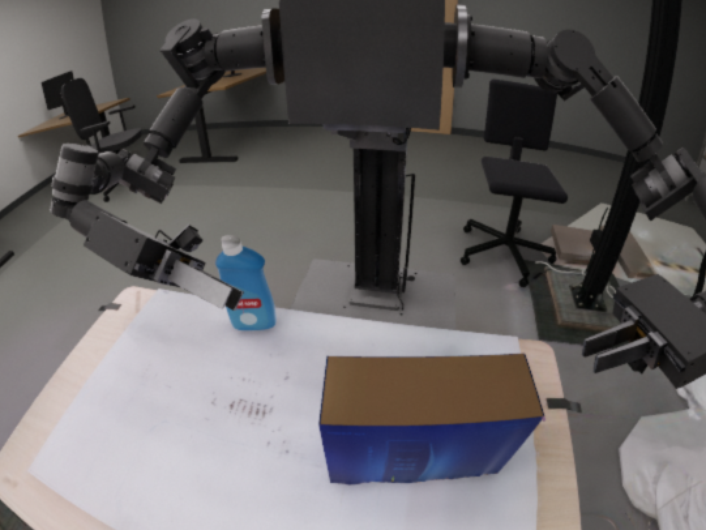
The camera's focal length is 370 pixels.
Depth of point column 407, row 464 from the viewer? Measure in inches. Return JSON.
=> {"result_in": 15.9}
Check whether point column 276, row 281 lies at a greater depth than point column 245, row 494. Return JSON.
=> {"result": true}
depth from camera for point column 461, row 488
Measure in inches. Return JSON.
=> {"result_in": 16.9}
From this vantage point, how far off is point column 170, row 119? Measure in inches. Return JSON.
=> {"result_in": 26.7}
In this image, which is closer: point column 388, row 22 or point column 466, row 525? Return JSON.
=> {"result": "point column 466, row 525"}
